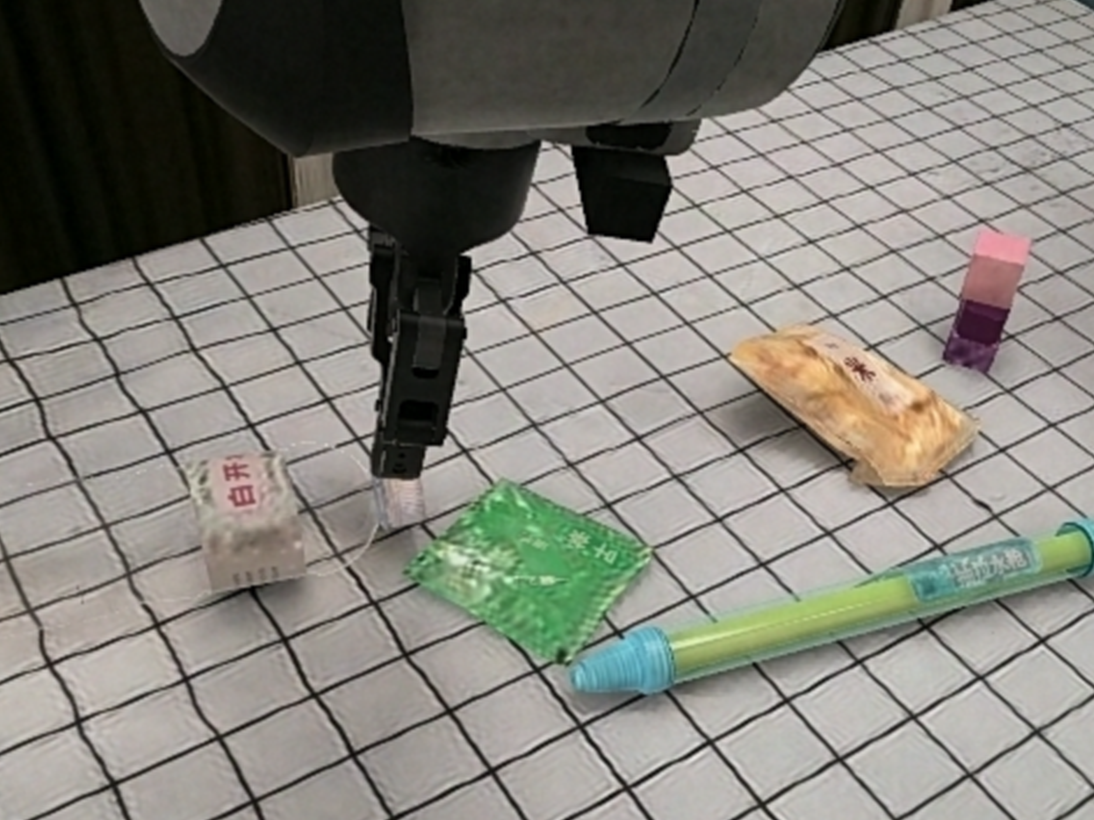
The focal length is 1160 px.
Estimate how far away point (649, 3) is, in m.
0.263
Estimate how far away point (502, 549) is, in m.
0.597
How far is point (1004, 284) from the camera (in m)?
0.722
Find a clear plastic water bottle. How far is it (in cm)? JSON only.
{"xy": [270, 495], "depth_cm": 54.1}
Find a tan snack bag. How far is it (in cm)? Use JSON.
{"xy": [927, 426], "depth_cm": 67.3}
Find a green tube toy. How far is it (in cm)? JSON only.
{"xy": [790, 621], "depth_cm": 55.7}
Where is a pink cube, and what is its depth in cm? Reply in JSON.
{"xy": [995, 263], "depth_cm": 71.5}
